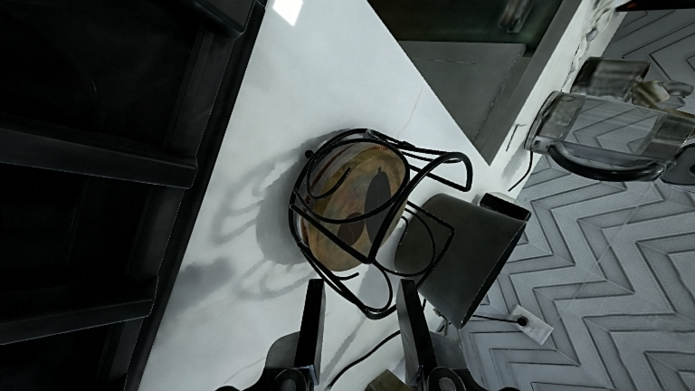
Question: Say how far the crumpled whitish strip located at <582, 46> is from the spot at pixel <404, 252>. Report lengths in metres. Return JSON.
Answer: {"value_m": 0.697}

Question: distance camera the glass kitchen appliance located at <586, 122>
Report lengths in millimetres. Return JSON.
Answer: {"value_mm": 512}

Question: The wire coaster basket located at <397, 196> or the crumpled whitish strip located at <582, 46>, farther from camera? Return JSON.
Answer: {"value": "crumpled whitish strip"}

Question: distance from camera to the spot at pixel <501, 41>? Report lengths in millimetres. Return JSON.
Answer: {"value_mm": 534}

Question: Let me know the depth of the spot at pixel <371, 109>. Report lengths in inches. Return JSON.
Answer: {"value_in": 7.2}

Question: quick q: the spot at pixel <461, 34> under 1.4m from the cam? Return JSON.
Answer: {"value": true}

